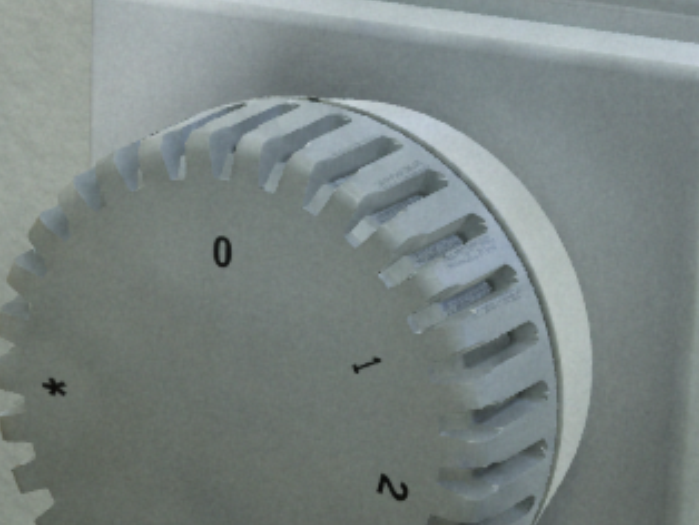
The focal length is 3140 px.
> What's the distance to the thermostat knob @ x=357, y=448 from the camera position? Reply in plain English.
It's 317 mm away.
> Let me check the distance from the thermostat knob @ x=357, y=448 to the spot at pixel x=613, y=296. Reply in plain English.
approx 37 mm
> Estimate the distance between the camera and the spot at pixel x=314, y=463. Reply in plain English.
The spot at pixel x=314, y=463 sits about 320 mm away.
